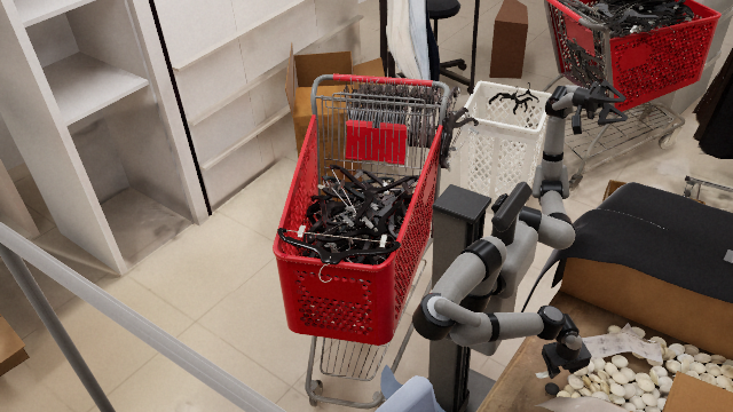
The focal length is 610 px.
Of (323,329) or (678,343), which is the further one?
(323,329)

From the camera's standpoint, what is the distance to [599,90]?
1.678 meters

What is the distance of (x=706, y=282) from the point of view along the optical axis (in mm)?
1706

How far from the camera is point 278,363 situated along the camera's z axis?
2742mm

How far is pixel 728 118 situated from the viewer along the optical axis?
2.889 meters

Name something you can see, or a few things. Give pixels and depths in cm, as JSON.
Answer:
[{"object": "white label strip", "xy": [611, 347], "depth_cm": 180.0}, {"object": "red shopping cart", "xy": [377, 144], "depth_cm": 252.5}, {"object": "black cloth", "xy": [643, 213], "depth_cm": 193.0}, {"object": "black hanger", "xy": [367, 193], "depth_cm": 231.3}]

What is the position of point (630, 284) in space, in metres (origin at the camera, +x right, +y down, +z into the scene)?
(0.794, 0.236, 1.840)

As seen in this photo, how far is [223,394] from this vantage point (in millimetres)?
703

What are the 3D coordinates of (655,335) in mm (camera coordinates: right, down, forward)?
(882, 396, 1866)

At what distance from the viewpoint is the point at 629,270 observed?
1.814m

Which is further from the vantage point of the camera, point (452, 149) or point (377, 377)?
point (377, 377)

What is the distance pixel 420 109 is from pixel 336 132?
79.4 centimetres

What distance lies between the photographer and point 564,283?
1.992m

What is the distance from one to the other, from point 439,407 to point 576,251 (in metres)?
1.090

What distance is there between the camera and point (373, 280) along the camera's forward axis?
1957 mm

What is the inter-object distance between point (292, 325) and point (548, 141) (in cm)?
108.3

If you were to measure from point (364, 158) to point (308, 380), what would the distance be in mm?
931

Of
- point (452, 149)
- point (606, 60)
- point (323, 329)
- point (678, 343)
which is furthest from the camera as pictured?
point (606, 60)
